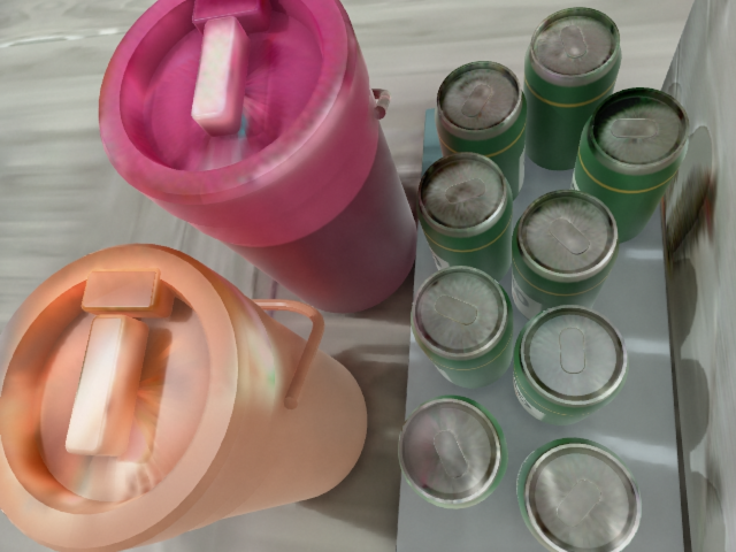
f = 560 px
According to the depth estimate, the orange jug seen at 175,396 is 0.243m from the camera.
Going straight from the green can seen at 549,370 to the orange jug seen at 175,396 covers 0.182m.
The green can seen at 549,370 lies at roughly 0.290m from the camera.
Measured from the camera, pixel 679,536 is 0.349m away.
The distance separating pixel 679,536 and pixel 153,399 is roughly 0.323m.
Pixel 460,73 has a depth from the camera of 0.358m.
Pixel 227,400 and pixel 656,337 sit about 0.303m from each other.
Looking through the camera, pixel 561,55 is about 0.344m away.
